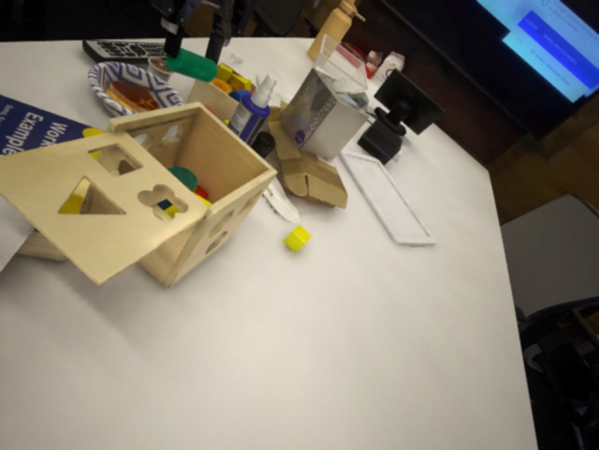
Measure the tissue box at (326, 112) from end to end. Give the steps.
Actual size ≈ 16.4 cm
Opposite edges: (301, 150), (349, 80)
Size in pixels = sqrt((349 - 301)^2 + (150 - 80)^2) = 85 px
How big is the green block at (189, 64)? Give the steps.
Actual size ≈ 6.5 cm
Opposite edges: (166, 56), (216, 73)
Size in pixels = sqrt((216 - 166)^2 + (73 - 56)^2) = 53 px
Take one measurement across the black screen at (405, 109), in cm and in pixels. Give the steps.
Actual size ≈ 25.3 cm
Opposite edges: (380, 87), (426, 127)
Size in pixels = sqrt((426 - 380)^2 + (127 - 87)^2) = 61 px
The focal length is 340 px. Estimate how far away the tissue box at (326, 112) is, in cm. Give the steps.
Distance from the camera = focal length * actual size / size in pixels = 340 * 16.4 / 85 = 65.6 cm
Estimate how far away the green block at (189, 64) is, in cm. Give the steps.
Distance from the camera = focal length * actual size / size in pixels = 340 * 6.5 / 53 = 41.7 cm
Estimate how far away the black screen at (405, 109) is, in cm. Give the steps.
Distance from the camera = focal length * actual size / size in pixels = 340 * 25.3 / 61 = 141.0 cm
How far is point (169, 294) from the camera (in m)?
0.41
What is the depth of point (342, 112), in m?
0.68
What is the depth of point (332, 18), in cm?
135.3
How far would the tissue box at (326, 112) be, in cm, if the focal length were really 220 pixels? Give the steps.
Distance from the camera = focal length * actual size / size in pixels = 220 * 16.4 / 85 = 42.4 cm
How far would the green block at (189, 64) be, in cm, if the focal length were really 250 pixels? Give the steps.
Distance from the camera = focal length * actual size / size in pixels = 250 * 6.5 / 53 = 30.7 cm
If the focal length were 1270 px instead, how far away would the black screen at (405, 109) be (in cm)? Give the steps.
Distance from the camera = focal length * actual size / size in pixels = 1270 * 25.3 / 61 = 526.7 cm
